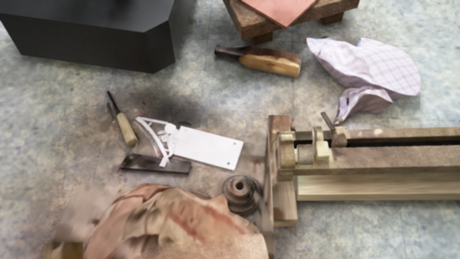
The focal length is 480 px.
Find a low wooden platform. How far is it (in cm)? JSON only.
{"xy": [259, 29], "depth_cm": 165.8}
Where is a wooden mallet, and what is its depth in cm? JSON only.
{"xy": [262, 59], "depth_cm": 165.2}
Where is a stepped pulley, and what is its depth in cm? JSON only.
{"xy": [238, 204], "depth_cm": 139.8}
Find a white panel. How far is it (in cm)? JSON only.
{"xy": [193, 143], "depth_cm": 154.3}
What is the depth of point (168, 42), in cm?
156.2
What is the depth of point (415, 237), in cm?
138.7
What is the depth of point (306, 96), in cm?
163.9
